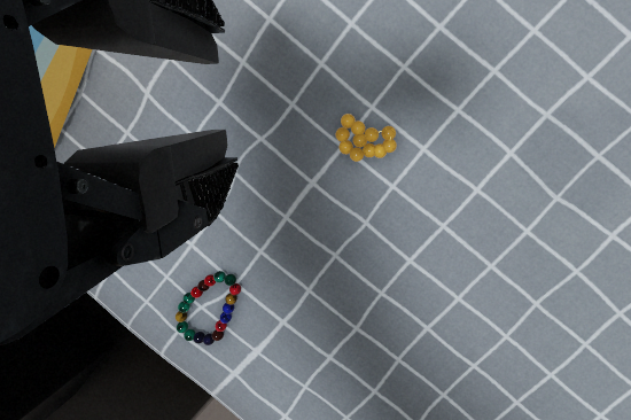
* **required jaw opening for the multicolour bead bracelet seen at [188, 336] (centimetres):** 4
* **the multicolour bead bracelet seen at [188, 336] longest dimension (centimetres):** 7
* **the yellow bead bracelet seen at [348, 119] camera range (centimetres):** 27
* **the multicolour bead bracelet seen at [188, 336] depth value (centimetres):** 31
